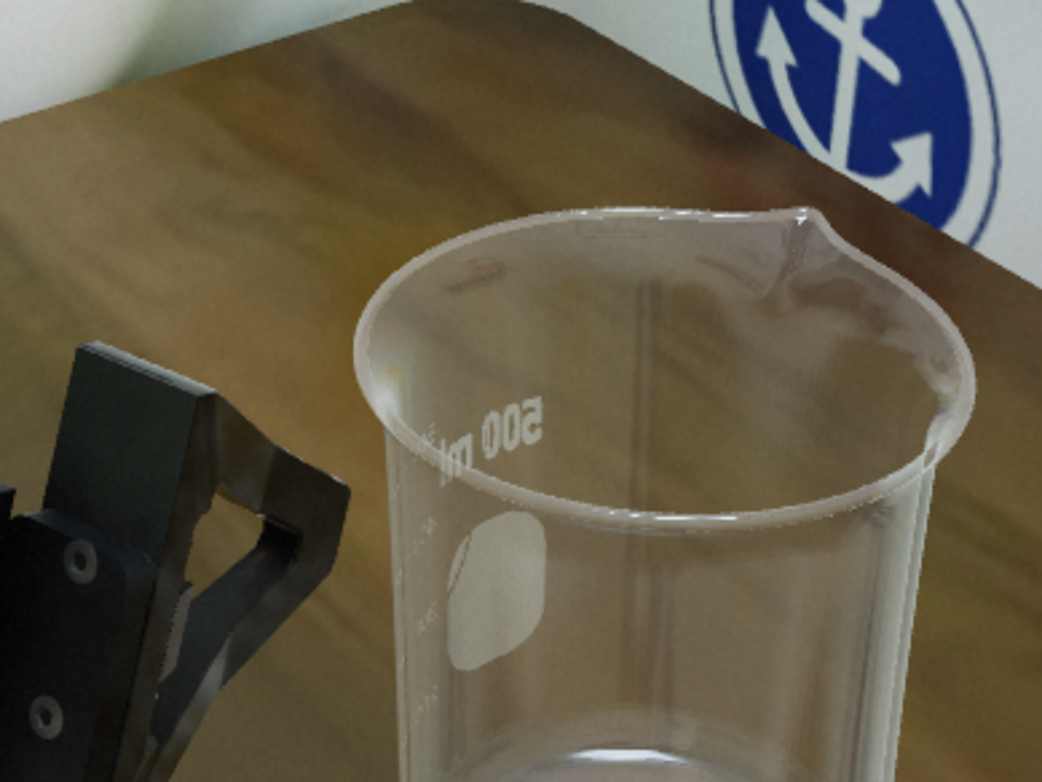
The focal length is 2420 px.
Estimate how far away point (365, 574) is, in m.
0.539
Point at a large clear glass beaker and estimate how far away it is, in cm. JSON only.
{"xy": [711, 542], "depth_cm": 35.9}
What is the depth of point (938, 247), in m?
0.655
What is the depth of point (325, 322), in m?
0.631
